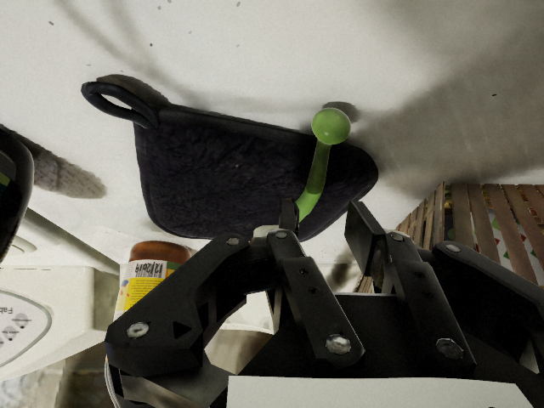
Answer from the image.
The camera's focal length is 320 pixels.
pointing at point column 369, row 147: required horizontal and vertical move
a: 1.4 inches left, then 1.0 inches down
b: 1.4 inches left, then 1.0 inches up
c: 1.4 inches right, then 1.0 inches up
d: 1.4 inches right, then 1.0 inches down
=> c
Tell me which is closer to the gripper: point column 452, row 148 or point column 518, row 237.
a: point column 518, row 237
b: point column 452, row 148
=> b
What is the distance between the camera and point column 369, row 147?
a: 2.6 inches
b: 7.9 inches
c: 4.5 inches
d: 1.5 inches
=> b
